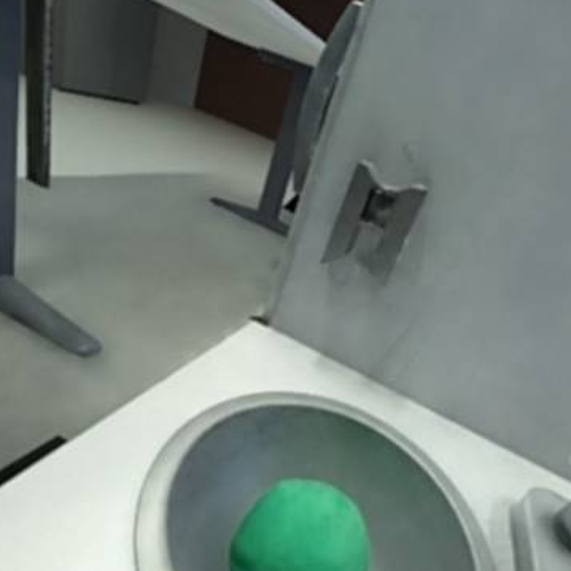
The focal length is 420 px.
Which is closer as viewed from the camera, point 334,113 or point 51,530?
point 51,530

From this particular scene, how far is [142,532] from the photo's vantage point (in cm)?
15.8

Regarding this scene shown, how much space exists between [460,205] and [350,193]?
0.066 metres

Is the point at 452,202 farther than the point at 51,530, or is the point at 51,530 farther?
the point at 452,202

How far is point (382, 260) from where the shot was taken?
0.253 metres

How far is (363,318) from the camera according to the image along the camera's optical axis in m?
0.288

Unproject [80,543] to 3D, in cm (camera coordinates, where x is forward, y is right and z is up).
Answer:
(15.2, -6.9, -9.1)

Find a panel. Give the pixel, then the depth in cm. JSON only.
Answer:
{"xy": [309, 156], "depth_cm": 30.8}

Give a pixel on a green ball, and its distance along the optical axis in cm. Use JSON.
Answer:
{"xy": [272, 560], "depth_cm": 17.1}

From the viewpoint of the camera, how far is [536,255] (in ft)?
0.752

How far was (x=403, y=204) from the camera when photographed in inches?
9.42

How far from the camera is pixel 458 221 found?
0.245 meters

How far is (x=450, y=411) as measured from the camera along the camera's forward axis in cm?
27.6

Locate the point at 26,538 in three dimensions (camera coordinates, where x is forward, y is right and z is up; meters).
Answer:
(0.150, -0.085, -0.087)

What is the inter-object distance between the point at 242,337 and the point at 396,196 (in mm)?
143

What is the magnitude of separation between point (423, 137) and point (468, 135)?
25mm

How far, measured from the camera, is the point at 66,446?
7.36 inches
